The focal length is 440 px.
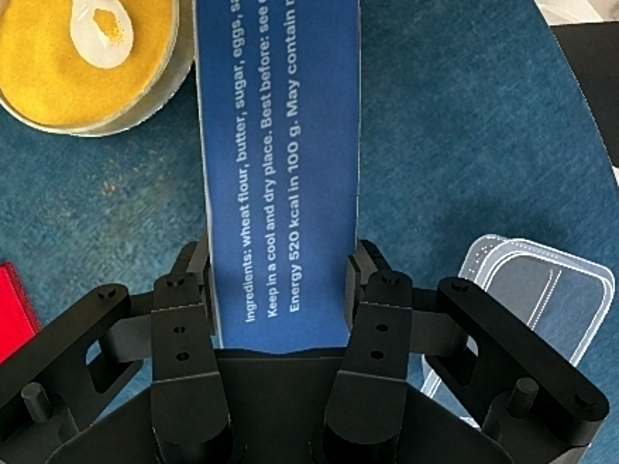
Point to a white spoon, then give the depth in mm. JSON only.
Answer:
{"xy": [109, 50], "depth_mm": 201}

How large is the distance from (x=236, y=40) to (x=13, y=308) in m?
0.305

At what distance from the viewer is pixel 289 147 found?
0.383ft

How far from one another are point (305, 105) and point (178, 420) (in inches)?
3.33

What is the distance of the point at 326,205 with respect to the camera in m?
0.125

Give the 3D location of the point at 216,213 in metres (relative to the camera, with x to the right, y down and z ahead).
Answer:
(-0.026, -0.005, 0.120)

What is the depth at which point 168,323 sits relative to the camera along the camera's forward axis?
8.6cm

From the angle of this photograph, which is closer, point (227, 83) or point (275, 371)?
point (275, 371)

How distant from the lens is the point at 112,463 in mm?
59

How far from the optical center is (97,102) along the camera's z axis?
0.676 ft

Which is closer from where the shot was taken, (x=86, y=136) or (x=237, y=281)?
(x=237, y=281)

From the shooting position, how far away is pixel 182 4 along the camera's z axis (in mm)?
230

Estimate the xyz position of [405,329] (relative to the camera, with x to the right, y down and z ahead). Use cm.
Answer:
(2.0, 2.0, 8.7)

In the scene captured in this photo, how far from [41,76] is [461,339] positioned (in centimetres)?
23.4

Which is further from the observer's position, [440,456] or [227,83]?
[227,83]

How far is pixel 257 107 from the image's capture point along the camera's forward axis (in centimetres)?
11.1

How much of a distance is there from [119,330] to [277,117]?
0.230 feet

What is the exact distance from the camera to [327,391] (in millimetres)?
78
